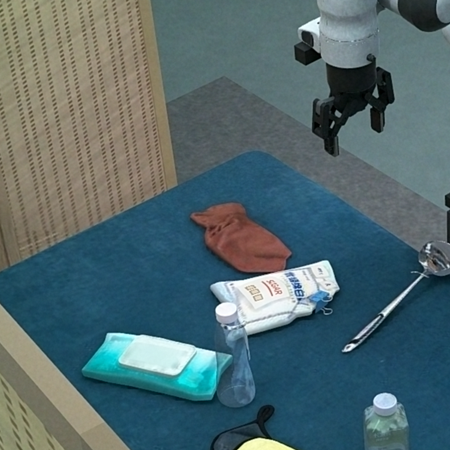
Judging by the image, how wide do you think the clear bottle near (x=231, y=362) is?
Approx. 0.05 m.
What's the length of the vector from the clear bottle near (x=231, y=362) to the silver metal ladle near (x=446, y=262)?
Approx. 0.48 m.
